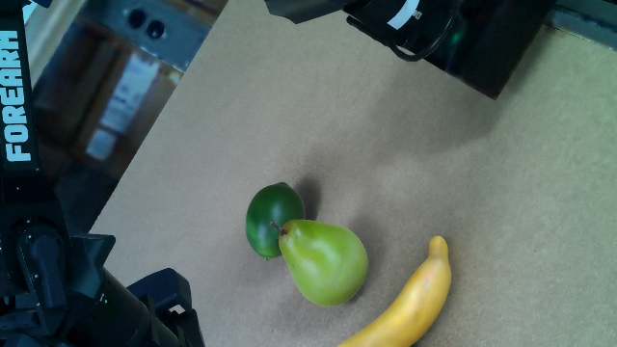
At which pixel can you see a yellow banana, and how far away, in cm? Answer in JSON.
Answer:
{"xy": [422, 286], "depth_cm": 122.2}

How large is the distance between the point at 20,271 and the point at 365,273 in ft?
1.438

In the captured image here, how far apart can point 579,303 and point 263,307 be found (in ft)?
1.357

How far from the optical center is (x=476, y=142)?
1.302m

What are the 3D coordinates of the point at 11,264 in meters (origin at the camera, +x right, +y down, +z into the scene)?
(-0.200, 0.061, 0.956)

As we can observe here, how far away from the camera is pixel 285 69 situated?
1608mm

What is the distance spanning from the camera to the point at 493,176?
126.5 centimetres

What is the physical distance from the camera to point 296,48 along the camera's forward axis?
161.0cm

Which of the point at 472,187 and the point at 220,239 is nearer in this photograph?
the point at 472,187

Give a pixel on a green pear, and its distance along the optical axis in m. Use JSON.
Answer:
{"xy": [319, 250], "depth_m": 1.307}

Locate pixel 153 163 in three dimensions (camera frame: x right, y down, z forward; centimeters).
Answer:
(-19.0, -1.2, 174.8)

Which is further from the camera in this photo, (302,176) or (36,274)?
(302,176)

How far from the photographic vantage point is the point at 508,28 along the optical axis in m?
1.253

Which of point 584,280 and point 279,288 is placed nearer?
point 584,280

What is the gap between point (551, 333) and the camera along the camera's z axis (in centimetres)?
113.2

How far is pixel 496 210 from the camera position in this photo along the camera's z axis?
48.91 inches

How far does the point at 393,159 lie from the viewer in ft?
4.545

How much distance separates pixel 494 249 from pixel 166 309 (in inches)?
11.53

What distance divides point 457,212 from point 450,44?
151 mm
